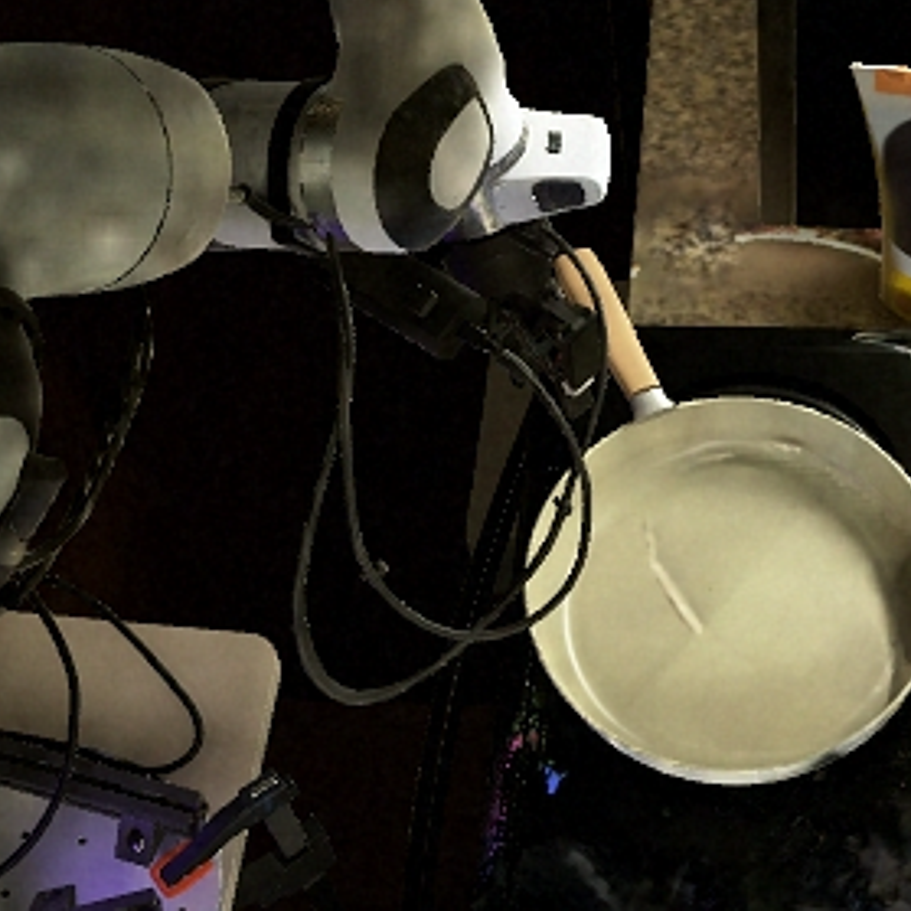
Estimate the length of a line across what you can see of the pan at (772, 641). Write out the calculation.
Physical size ~ 27.0 cm
Opposite edges: (578, 715), (790, 402)
Apparent size = sqrt((790 - 578)**2 + (715 - 402)**2) = 378 px
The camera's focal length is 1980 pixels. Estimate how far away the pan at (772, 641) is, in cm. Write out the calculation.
Distance from the camera = focal length * physical size / apparent size = 1980 * 27.0 / 378 = 141.4 cm
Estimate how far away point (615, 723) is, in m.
1.333
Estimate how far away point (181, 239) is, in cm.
87.3
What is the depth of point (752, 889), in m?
1.276
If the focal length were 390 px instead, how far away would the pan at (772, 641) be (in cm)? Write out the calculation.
Distance from the camera = focal length * physical size / apparent size = 390 * 27.0 / 378 = 27.9 cm
